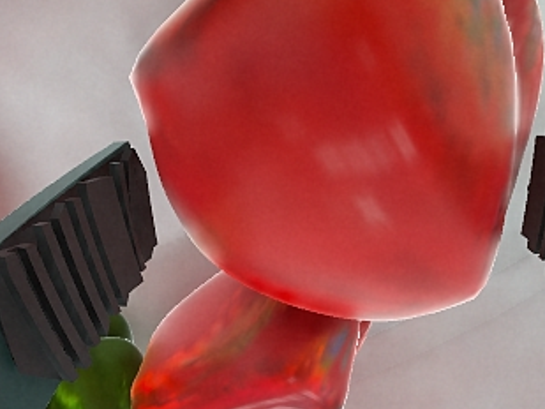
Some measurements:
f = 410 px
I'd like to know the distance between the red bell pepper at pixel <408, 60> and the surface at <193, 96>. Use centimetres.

Just about 2.6 centimetres.

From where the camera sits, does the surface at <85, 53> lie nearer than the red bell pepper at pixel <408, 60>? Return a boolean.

false

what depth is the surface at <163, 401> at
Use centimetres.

11.8 centimetres or so.

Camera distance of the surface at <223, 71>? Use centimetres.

Its depth is about 4.5 centimetres.

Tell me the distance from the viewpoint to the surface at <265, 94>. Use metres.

Roughly 0.044 metres.

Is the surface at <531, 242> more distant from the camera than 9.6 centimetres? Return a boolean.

false

